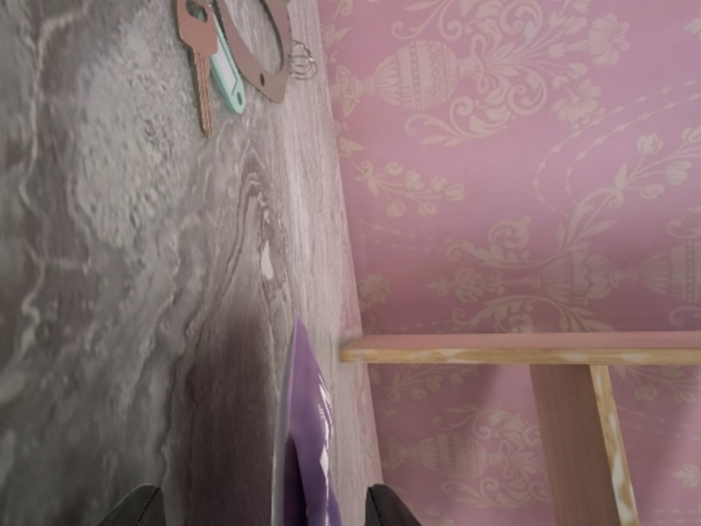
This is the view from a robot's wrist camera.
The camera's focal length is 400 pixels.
Query: Is it the spot at (334,464) or the spot at (227,440) that's farther from the camera?
Result: the spot at (334,464)
Query: what is distance between the wooden shelf @ (579,423) and the spot at (227,440)
Result: 355 millimeters
Query: How far does the camera sit from the wooden shelf @ (579,423)?
Result: 411 millimeters
Query: How far is the spot at (42,388) from where the picture was taken?
Result: 76 millimeters
Query: Could you work out the distance between the spot at (342,135) and the spot at (540,135)?
Result: 232 millimeters
